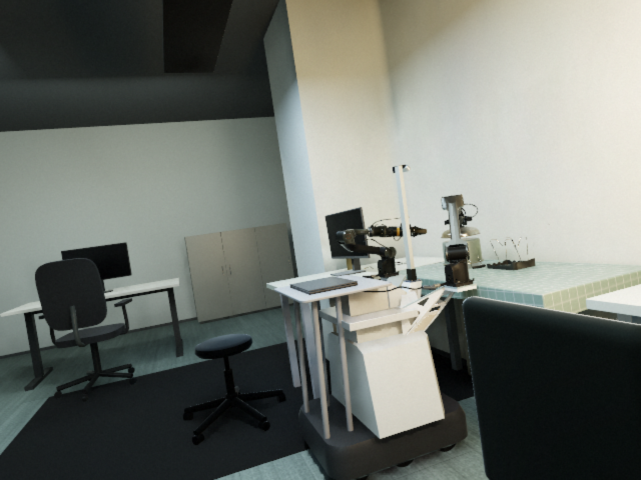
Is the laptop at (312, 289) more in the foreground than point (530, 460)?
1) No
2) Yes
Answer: 1) No
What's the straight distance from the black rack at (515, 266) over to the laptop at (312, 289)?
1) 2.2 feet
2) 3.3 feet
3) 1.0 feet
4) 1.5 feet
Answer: 2) 3.3 feet
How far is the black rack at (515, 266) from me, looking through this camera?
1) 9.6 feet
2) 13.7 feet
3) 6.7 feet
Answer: 3) 6.7 feet
